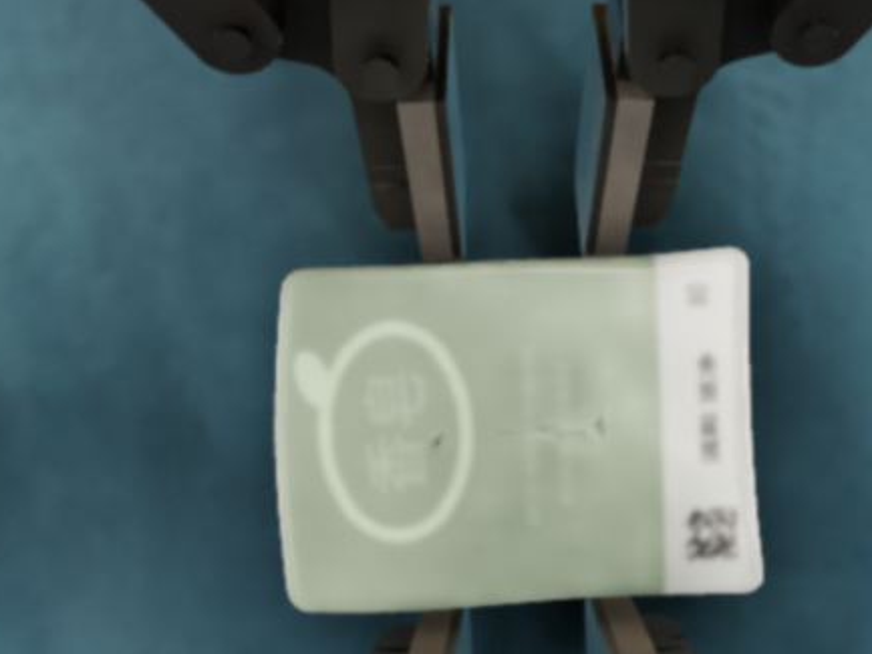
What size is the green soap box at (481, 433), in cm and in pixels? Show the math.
Actual size ~ 7.1 cm
Edge pixels: (276, 444), (750, 420)
Size in pixels = sqrt((750 - 276)**2 + (444 - 420)**2) = 475 px
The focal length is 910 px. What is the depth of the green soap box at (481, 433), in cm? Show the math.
Depth = focal length * actual size / size in pixels = 910 * 7.1 / 475 = 13.6 cm
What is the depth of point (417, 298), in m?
0.133
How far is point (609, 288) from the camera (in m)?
0.134
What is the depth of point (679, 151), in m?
0.134
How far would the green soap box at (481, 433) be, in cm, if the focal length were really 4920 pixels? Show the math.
Depth = focal length * actual size / size in pixels = 4920 * 7.1 / 475 = 73.5 cm
